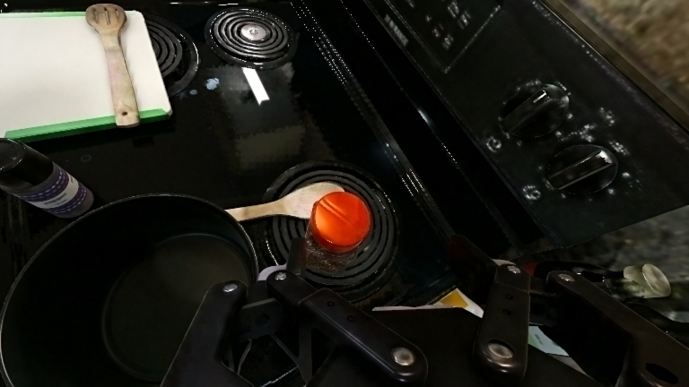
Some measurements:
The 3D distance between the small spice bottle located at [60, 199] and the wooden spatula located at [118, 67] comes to 0.238 metres.
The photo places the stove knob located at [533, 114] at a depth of 0.260 metres.
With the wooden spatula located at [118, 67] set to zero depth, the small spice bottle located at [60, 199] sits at -0.115 metres.
